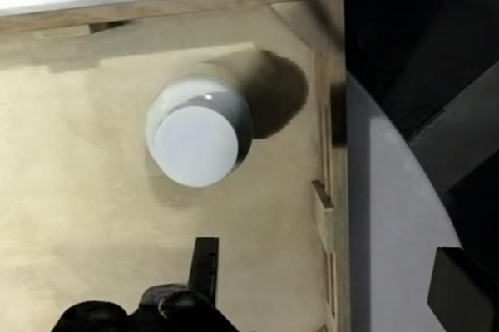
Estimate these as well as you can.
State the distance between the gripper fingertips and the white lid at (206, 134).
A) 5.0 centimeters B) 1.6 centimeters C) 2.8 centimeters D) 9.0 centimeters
D

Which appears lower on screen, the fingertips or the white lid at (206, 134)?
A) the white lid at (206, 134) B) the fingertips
B

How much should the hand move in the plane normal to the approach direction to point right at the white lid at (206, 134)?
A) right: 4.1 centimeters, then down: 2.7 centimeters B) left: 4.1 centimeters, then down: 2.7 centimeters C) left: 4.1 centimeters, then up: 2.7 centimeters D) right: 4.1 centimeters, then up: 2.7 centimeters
C

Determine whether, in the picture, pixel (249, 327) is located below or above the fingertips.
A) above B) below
B

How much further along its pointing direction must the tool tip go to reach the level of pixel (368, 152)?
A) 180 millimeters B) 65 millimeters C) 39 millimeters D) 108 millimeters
A

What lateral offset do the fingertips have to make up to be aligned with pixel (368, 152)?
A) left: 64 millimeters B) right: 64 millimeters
B

